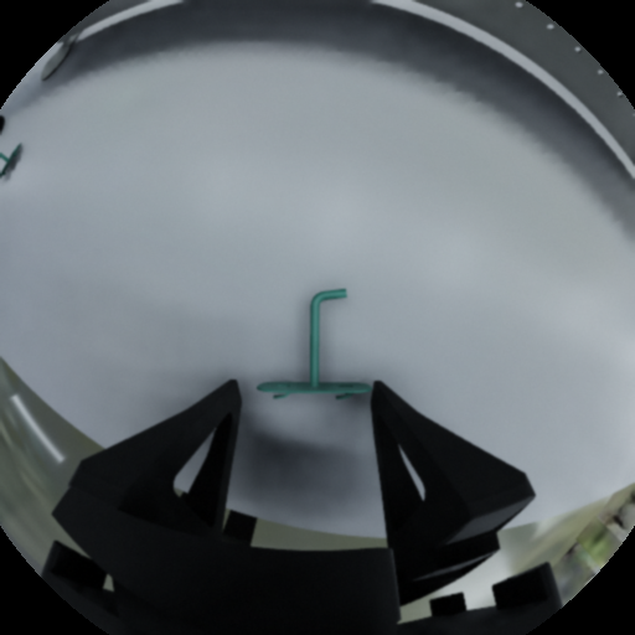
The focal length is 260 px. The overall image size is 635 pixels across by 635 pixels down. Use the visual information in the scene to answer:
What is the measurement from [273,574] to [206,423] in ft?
0.187

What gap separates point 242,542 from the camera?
30.1 centimetres

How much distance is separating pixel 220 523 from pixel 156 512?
0.046 meters

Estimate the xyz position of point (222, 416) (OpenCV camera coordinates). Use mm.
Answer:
(-35, 37, 88)

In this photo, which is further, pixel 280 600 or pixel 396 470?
pixel 396 470

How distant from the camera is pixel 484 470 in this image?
1.67 inches

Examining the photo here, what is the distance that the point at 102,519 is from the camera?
0.090ft

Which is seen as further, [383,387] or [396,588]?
[383,387]

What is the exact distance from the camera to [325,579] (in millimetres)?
25

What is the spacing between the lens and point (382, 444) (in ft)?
0.302

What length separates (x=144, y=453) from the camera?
48 mm

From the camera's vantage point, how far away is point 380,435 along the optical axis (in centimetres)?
9.5

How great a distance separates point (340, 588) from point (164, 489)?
4.7 centimetres

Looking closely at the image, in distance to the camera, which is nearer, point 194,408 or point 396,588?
point 396,588

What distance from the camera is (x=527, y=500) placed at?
0.032 m

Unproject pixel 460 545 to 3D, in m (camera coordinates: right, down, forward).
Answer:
(0.035, 0.056, 0.040)

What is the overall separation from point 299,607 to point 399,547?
5.9cm
